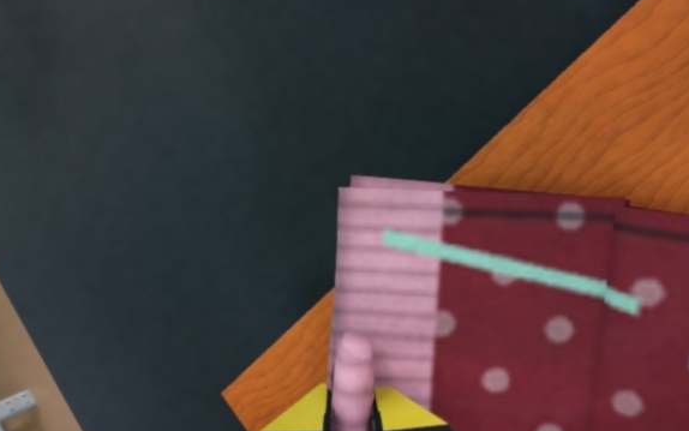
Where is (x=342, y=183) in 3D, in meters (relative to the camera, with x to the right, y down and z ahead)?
(-0.001, -0.017, 0.326)

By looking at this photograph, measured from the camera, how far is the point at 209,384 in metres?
0.40

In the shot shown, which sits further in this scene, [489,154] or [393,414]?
[489,154]

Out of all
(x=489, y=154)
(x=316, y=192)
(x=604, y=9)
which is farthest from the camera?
(x=316, y=192)

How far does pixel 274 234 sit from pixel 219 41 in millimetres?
115

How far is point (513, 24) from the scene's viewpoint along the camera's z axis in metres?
0.27

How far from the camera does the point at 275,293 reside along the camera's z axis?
36.0cm

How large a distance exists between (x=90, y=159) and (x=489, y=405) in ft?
1.07

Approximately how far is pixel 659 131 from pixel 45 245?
0.42m

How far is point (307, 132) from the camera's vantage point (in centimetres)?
33.2

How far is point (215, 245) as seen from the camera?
37.7 centimetres

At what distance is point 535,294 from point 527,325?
0.034 feet

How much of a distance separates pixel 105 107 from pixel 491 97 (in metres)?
0.26

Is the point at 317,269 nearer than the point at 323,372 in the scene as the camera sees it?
No

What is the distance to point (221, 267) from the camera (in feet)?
1.24

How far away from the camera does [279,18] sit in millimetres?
329

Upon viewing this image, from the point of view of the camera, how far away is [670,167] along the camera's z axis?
184mm

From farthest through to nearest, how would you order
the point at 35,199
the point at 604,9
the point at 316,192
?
the point at 35,199 > the point at 316,192 > the point at 604,9

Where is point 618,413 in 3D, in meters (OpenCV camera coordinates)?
(0.085, 0.062, 0.193)

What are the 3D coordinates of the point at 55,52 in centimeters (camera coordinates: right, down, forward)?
(-19.7, -11.2, 41.9)

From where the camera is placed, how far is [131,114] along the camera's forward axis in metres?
0.39

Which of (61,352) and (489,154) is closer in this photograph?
(489,154)

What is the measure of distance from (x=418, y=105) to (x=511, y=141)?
0.10 meters
